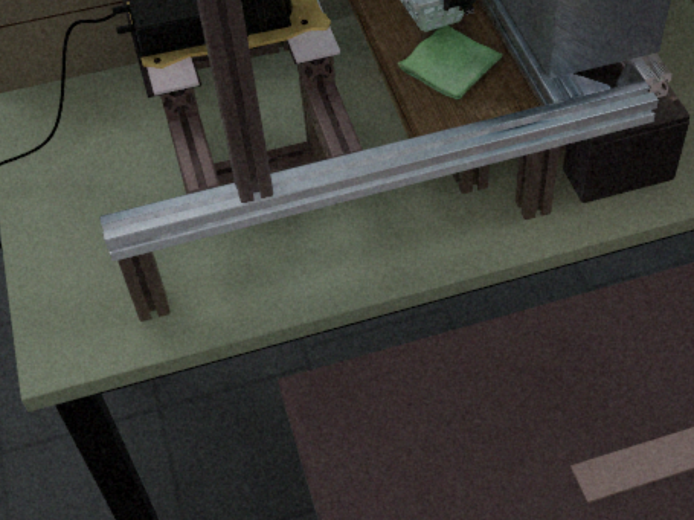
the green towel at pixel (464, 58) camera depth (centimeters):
144
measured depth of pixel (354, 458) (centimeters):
123
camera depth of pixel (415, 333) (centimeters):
222
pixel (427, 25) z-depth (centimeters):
145
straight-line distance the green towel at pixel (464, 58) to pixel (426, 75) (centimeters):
6
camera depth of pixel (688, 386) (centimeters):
126
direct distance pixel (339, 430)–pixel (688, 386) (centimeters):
42
